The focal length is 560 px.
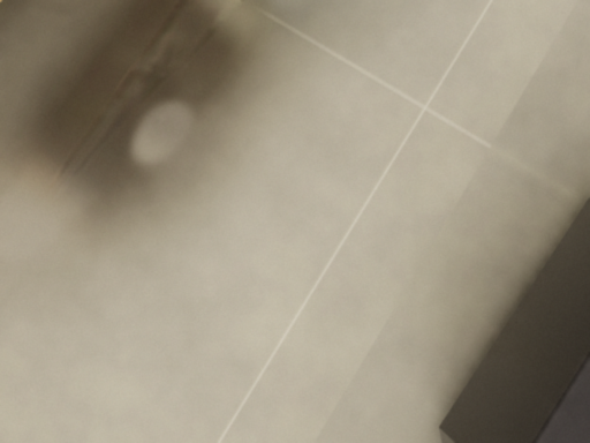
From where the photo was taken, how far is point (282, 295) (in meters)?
0.71

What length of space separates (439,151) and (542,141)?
0.448 feet

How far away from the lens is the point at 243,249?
71.8cm

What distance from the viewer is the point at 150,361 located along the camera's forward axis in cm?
70.0

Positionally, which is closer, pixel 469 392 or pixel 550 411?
pixel 550 411

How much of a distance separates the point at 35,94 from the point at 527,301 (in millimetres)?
681

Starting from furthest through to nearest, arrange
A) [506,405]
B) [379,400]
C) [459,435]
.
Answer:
[379,400], [459,435], [506,405]

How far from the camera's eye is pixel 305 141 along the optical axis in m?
0.74

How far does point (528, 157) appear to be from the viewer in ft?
2.40

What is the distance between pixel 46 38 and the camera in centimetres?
75.5

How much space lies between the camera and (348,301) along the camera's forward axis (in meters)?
0.71

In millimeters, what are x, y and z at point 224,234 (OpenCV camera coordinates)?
(-92, 17, 720)

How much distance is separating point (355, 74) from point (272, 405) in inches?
17.44

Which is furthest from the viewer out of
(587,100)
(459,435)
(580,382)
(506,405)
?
(587,100)

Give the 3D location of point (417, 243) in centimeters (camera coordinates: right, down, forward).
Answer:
(15.8, 2.9, 71.8)

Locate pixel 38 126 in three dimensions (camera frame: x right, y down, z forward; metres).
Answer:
(-0.340, -0.126, 0.739)

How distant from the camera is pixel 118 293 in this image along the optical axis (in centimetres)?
71.1

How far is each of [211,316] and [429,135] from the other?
369 millimetres

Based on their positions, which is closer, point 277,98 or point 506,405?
point 506,405

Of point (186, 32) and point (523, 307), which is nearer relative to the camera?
point (523, 307)

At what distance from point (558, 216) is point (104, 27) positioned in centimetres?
65.4

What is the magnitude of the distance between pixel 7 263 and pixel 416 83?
1.917 ft

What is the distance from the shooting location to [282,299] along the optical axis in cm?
71.0
